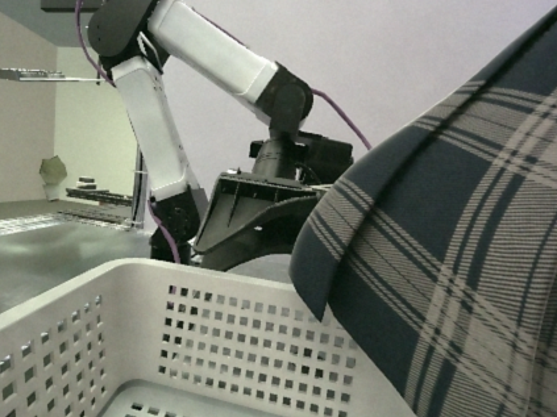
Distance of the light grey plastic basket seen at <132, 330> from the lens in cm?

19.1

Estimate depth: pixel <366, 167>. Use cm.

15.6

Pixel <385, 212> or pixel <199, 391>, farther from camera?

pixel <199, 391>

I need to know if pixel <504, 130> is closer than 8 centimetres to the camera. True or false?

false

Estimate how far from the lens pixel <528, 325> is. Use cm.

10.4

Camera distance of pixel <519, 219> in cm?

11.2

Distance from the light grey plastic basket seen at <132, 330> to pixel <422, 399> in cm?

19.9

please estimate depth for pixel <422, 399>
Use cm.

12.3

